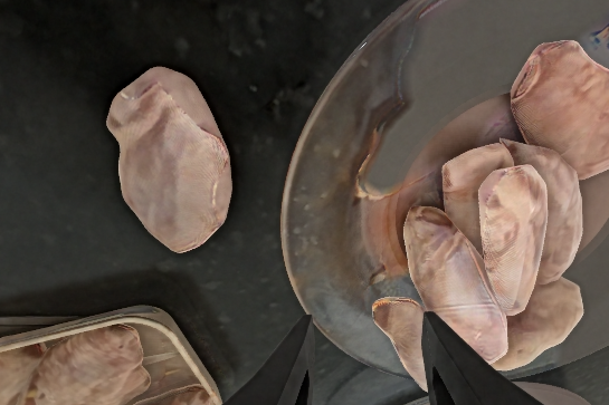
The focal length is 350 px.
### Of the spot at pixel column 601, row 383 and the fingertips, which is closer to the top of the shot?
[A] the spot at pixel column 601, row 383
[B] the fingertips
B

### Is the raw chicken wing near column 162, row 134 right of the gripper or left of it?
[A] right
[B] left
B

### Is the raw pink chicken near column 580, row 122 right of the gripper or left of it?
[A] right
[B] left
A

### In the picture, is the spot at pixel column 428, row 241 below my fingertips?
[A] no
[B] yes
A

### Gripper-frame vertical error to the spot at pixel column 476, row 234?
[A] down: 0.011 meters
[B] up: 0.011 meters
A

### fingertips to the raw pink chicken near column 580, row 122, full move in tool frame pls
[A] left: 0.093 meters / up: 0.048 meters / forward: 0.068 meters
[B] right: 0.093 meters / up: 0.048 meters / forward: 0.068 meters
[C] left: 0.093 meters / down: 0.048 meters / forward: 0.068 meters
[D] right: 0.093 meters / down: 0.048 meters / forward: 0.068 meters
B

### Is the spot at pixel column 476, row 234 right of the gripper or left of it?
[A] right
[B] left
A

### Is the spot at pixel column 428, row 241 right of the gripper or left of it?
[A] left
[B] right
B

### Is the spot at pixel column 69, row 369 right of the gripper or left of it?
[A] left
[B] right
A

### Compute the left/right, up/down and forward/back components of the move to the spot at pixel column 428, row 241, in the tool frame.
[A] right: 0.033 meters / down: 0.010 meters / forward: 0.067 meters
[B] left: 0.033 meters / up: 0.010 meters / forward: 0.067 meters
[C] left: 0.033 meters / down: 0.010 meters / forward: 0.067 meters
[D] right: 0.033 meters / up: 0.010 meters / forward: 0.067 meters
A

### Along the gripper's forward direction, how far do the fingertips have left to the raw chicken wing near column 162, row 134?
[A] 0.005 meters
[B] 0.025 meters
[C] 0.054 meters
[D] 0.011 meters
C

